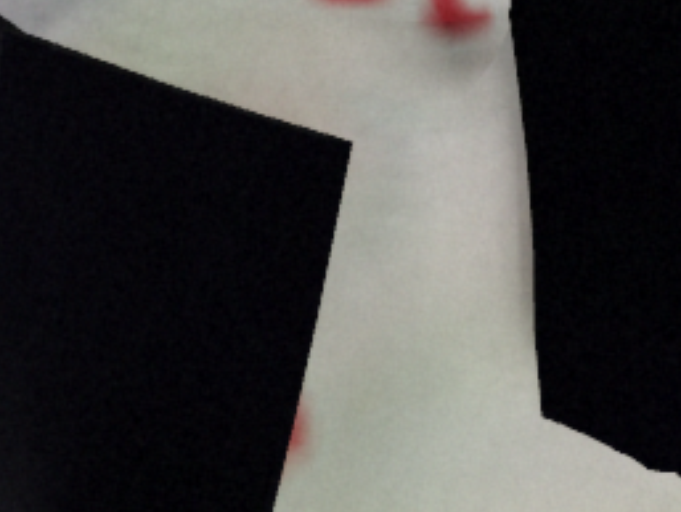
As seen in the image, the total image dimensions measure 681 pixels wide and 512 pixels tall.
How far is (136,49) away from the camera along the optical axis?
0.191m

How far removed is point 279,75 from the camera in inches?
7.67

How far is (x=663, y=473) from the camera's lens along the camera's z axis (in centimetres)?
21.3

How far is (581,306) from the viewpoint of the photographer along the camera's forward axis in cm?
20.4

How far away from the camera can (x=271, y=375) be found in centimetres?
10.7

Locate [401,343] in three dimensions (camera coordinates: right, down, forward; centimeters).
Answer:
(0.6, 0.9, 20.3)

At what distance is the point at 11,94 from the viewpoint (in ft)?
0.426

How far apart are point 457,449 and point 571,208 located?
0.028 m

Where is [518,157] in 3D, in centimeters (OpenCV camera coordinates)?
(1.9, -1.0, 20.3)

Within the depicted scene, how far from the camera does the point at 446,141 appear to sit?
199 millimetres

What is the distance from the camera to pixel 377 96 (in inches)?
7.76

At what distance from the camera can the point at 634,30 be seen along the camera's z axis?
0.200 m

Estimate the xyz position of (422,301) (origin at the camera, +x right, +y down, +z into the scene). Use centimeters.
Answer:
(0.9, 0.5, 20.2)
